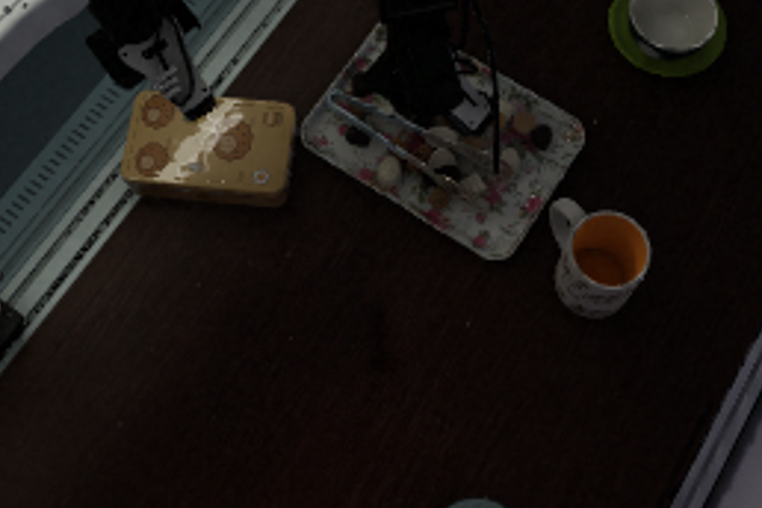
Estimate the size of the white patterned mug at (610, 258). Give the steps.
Real size ≈ 10.1 cm
Edge pixels: (561, 258), (649, 258)
Apparent size = 649 - 561 = 88 px
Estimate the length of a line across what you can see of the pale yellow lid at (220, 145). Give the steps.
Real size ≈ 19.4 cm
Edge pixels: (127, 137), (291, 152)
Apparent size = sqrt((291 - 127)^2 + (152 - 137)^2) = 165 px
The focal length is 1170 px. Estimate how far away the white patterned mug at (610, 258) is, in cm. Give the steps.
Distance from the camera = focal length * real size / apparent size = 1170 * 10.1 / 88 = 134.3 cm
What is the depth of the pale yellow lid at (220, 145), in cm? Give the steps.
Distance from the camera = focal length * real size / apparent size = 1170 * 19.4 / 165 = 137.6 cm
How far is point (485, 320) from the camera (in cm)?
135.6
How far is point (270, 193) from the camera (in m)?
1.353
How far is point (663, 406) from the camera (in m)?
1.323
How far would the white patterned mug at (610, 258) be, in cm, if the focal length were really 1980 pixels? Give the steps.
Distance from the camera = focal length * real size / apparent size = 1980 * 10.1 / 88 = 227.2 cm
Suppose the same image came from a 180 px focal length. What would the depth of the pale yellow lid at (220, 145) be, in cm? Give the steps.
Distance from the camera = focal length * real size / apparent size = 180 * 19.4 / 165 = 21.2 cm
